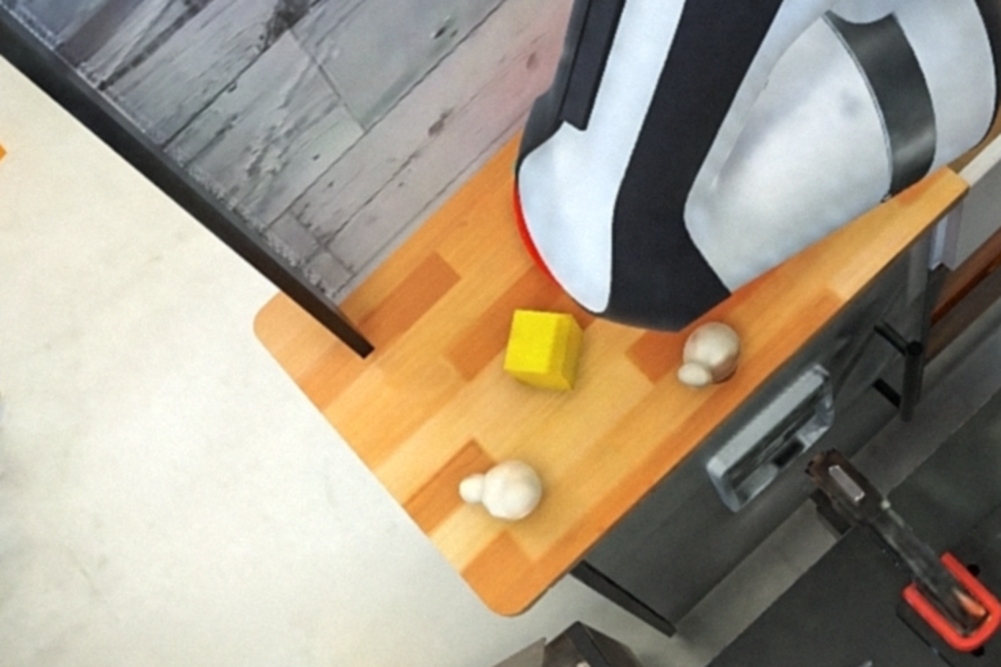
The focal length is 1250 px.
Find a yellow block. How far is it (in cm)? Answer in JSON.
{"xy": [552, 344], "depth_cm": 77.4}
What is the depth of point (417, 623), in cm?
136.7
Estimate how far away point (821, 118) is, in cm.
42.0
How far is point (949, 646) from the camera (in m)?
0.565
